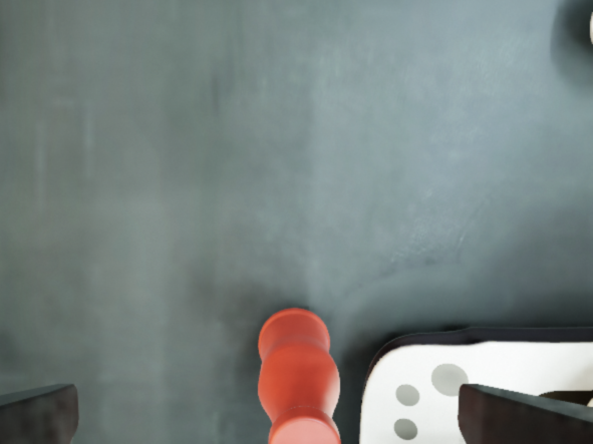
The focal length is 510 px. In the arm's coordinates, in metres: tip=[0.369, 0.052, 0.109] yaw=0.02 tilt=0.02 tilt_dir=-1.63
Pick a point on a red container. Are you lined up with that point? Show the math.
Red container: pixel (296, 351)
Going straight down, the gripper lands at: (270, 274)
Offset right in the image ~ 0.009 m
Offset up in the image ~ -0.015 m
Image right, in the arm's axes = (cos(yaw), sin(yaw)) = (cos(0.02), sin(0.02)) = (1.000, 0.020)
Image up, in the arm's axes = (-sin(yaw), cos(yaw)) = (-0.020, 1.000)
Move = offset right * image right + offset up * image up = 0.009 * (1.000, 0.020) + (-0.015) * (-0.020, 1.000) = (0.009, -0.015) m
New position = tip + move = (0.369, 0.052) + (0.009, -0.015) = (0.378, 0.037) m
Length of the move = sqrt(0.009**2 + (-0.015)**2) = 0.017 m
Lined up (within 0.02 m)? 0.017 < 0.02, so yes
